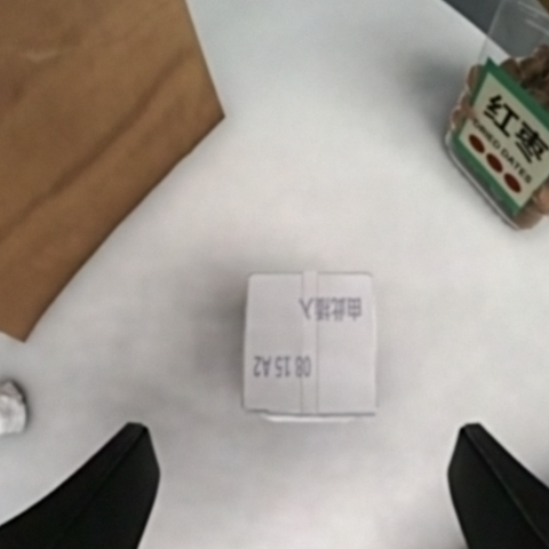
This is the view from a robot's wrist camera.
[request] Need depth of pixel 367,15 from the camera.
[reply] 315 mm
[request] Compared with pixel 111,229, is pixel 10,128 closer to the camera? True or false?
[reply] True
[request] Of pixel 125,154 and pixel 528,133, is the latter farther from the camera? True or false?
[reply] False
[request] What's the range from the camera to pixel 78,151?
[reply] 198 mm
